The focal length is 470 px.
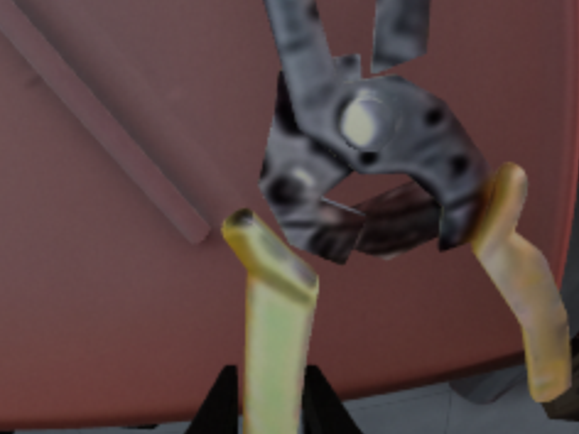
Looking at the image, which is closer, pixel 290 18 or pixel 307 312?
pixel 290 18

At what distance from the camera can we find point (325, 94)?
0.075 metres

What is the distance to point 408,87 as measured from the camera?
0.242ft

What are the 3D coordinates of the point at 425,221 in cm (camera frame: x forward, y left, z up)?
(9.1, -2.7, -0.1)

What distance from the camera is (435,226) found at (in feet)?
0.302

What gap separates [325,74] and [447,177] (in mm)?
28

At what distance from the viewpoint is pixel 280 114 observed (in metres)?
0.079

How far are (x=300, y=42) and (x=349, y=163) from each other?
0.86 inches

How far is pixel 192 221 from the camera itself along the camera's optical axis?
0.121 metres

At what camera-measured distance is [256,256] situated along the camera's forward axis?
0.088 meters

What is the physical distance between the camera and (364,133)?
74 millimetres

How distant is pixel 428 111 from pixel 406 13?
1.7 centimetres

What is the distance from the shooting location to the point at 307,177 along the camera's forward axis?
8.4 centimetres

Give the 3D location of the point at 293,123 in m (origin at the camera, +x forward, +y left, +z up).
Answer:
(0.079, -0.001, 0.016)

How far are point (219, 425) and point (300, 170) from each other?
51 millimetres
